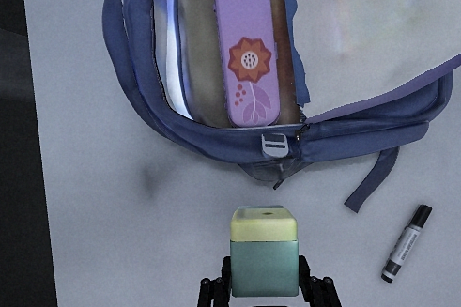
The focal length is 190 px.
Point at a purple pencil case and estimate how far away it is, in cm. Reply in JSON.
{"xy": [241, 15], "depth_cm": 26.2}
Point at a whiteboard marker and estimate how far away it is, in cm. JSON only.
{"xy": [401, 248], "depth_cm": 31.5}
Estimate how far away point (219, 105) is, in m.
0.31
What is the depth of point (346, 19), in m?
0.21
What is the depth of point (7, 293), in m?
1.14
